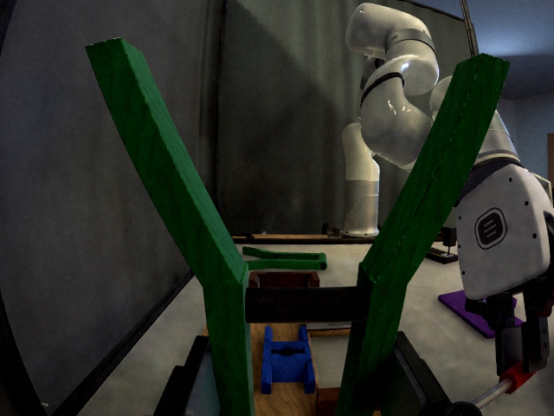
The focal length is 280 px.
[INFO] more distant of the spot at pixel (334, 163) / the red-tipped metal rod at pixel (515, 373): the spot at pixel (334, 163)
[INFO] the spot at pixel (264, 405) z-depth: 17.8 cm
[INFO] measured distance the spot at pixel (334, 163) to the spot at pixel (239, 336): 109.4 cm
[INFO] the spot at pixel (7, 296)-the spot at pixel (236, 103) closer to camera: the spot at pixel (7, 296)
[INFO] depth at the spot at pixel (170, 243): 82.9 cm
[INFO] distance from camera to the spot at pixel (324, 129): 111.3 cm
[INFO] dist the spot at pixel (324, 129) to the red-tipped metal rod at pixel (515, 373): 107.8 cm
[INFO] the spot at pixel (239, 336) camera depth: 8.2 cm
